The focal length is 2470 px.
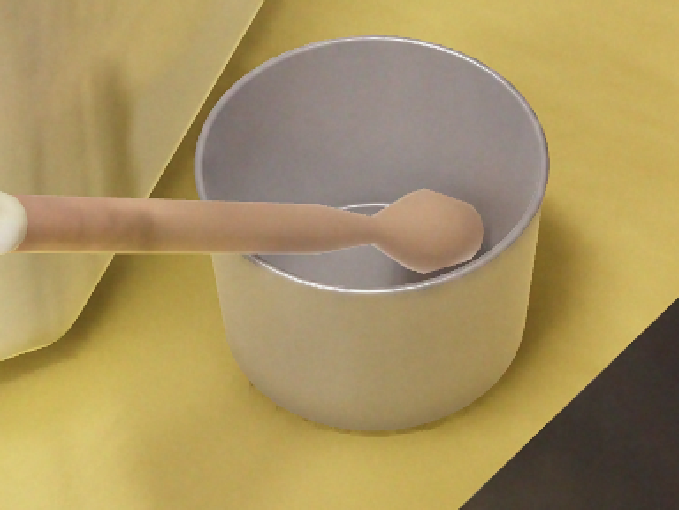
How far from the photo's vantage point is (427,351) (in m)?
0.701

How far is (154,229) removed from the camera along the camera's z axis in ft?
2.088

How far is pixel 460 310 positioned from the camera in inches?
27.27

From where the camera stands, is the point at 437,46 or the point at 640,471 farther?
the point at 437,46

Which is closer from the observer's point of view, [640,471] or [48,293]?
[640,471]

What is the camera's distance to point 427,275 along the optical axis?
0.768 m

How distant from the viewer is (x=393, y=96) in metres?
0.755

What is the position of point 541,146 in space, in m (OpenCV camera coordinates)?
(0.058, -0.031, 0.709)

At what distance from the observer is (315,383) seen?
0.715m

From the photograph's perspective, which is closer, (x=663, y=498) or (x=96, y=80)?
(x=663, y=498)

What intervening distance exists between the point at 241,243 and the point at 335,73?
9.7cm

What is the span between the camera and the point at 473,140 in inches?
29.63

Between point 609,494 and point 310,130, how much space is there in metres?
0.312

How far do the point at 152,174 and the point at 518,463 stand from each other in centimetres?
32.4

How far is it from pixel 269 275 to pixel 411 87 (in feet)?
0.317

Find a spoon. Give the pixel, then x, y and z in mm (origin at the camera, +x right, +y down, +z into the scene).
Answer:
[274, 229], at (-18, -7, 679)

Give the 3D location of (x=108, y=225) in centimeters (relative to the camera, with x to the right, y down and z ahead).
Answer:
(-5.8, -0.7, 62.1)

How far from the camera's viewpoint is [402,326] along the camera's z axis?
689mm
